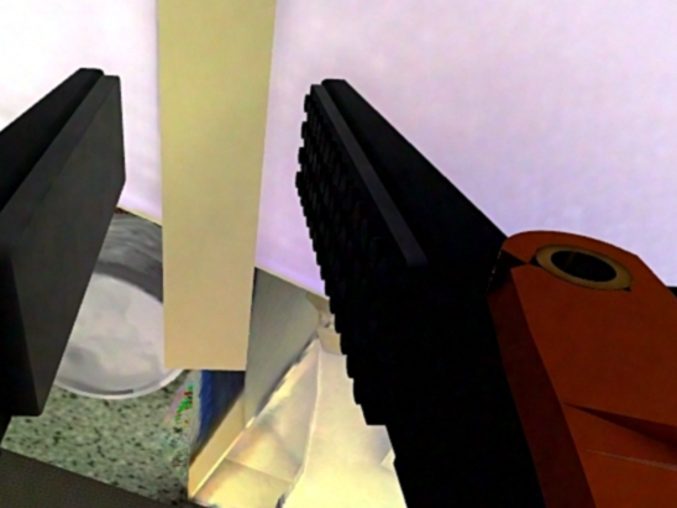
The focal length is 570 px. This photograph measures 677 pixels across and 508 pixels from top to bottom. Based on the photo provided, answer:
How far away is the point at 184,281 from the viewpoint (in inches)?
5.94

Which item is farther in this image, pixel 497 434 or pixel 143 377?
pixel 143 377

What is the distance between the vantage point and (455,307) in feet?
0.152

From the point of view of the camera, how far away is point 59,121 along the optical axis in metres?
0.070

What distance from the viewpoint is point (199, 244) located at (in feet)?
0.479

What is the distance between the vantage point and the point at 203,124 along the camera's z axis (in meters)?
0.131

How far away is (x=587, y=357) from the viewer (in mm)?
33

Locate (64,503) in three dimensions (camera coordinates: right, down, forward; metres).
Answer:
(-0.649, 0.595, 1.236)

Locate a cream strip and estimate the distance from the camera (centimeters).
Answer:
(209,210), 14.2 centimeters

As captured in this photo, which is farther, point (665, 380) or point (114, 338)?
point (114, 338)

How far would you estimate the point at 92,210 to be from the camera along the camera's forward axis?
7.5 centimetres

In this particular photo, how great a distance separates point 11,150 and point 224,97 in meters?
0.074

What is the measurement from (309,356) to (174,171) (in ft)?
1.816

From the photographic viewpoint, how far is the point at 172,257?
14.6 centimetres

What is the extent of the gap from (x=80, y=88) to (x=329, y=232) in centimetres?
4.5

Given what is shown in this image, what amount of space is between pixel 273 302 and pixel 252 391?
0.119 m

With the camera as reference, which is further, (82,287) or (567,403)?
(82,287)

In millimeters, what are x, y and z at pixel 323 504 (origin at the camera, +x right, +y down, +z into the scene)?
(-22, 305, 691)
